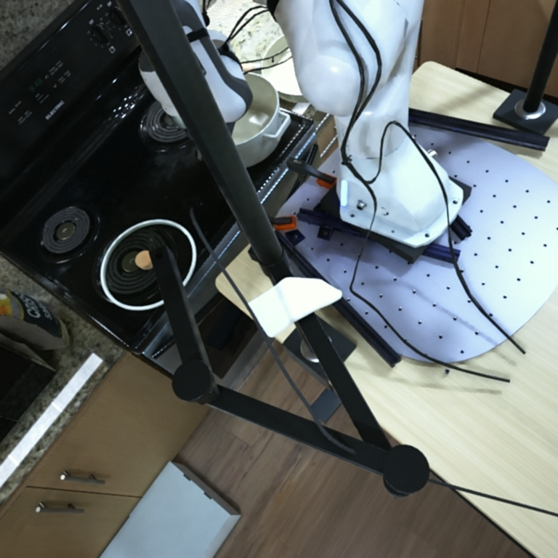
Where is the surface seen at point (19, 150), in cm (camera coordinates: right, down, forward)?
(-66.9, -33.1, 127.5)

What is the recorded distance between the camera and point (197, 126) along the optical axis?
13.89 inches

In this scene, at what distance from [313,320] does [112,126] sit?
1.205 metres

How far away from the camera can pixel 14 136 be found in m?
1.254

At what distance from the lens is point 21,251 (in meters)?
1.333

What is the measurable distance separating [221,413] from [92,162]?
3.496 feet

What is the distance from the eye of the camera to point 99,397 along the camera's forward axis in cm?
126.7

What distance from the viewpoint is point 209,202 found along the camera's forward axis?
1.274 metres

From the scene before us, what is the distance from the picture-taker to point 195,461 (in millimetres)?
1896

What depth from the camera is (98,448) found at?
1375 millimetres

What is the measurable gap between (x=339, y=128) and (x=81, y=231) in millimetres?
841

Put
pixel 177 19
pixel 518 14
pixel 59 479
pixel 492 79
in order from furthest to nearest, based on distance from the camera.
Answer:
pixel 492 79 > pixel 518 14 > pixel 59 479 > pixel 177 19

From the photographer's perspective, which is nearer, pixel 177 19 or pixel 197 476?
pixel 177 19

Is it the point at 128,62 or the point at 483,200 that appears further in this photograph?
the point at 128,62

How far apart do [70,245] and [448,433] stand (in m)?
1.020

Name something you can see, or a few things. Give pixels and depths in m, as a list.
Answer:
- cabinet door (147, 414): 1.506 m

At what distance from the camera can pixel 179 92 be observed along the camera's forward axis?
1.066 feet

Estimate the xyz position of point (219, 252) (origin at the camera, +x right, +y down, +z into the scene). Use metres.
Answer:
(-0.146, -0.066, 1.222)
